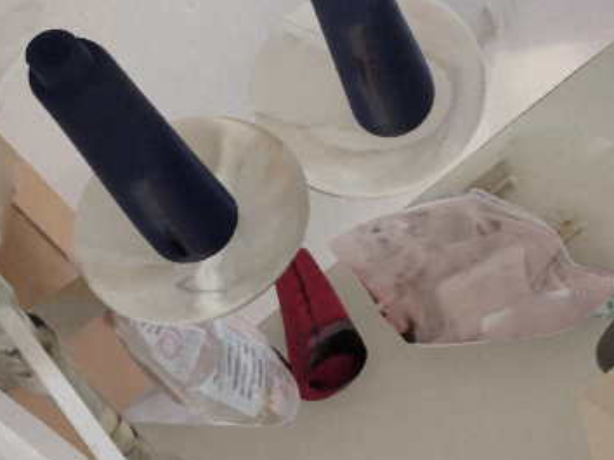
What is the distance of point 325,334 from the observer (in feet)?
2.96

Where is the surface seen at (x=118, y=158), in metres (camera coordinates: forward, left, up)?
(0.659, 0.083, 0.031)

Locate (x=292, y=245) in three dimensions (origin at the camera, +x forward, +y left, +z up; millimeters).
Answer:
(710, 7, -8)

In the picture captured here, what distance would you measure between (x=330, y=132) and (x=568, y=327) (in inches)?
8.98

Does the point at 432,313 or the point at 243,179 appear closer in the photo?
the point at 243,179

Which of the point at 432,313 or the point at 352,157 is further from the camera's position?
the point at 432,313

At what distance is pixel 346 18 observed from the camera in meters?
0.66

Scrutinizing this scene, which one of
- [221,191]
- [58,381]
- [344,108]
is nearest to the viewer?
[58,381]

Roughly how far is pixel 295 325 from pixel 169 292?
0.22 meters

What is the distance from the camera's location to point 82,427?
64.3cm

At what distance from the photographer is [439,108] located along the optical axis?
757mm

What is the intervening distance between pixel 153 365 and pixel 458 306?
0.662 feet

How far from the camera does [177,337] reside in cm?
84.1

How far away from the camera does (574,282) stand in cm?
90.8

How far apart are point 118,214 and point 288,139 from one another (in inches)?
3.71

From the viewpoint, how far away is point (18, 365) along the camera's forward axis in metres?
0.74

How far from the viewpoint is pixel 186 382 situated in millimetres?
822
